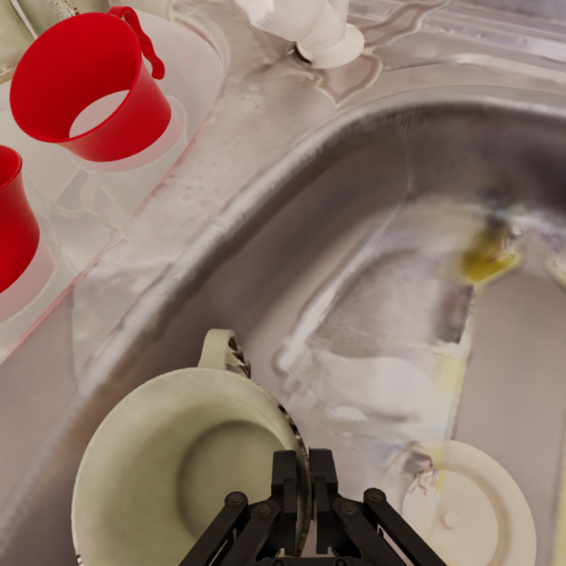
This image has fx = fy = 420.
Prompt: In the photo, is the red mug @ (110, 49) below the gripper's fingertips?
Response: no

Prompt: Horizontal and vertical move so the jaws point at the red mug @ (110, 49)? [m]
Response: 0.120 meters to the left, 0.177 meters up

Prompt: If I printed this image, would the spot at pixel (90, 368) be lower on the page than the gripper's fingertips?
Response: no

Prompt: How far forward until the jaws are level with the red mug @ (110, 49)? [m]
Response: 0.172 meters

